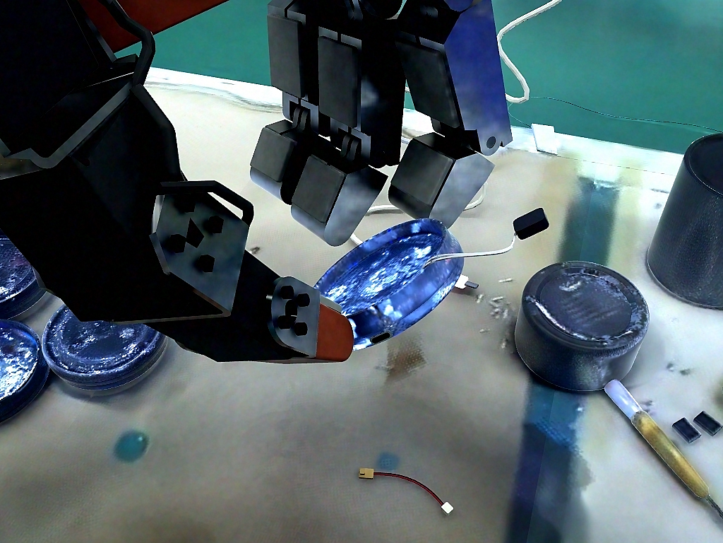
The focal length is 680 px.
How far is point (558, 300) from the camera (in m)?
0.356
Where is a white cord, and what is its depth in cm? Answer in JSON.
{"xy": [553, 4], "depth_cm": 41.7}
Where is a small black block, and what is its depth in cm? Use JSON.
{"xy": [688, 427], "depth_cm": 33.6}
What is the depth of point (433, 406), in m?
0.352
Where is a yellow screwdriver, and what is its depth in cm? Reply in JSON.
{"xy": [624, 396], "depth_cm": 34.2}
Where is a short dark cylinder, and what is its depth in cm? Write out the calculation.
Pixel: (591, 332)
Edge pixels: (553, 383), (604, 265)
Size in pixels = √((604 - 553)² + (383 - 265)²) = 129 px
True size ≈ 7.0 cm
Depth = focal length × true size / size in pixels = 680 × 7.0 / 129 = 36.9 cm
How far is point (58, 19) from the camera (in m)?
0.137
